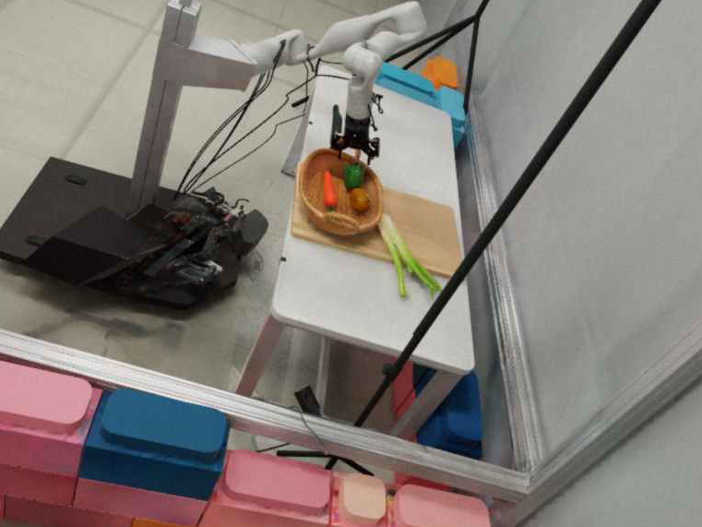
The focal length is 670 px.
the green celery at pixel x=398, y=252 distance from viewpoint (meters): 2.04
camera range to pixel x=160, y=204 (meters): 2.51
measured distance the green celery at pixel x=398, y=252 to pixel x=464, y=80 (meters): 1.51
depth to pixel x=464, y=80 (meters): 3.22
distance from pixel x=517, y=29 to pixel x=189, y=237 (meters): 1.71
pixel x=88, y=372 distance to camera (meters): 1.52
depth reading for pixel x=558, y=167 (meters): 2.22
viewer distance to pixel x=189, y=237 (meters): 2.37
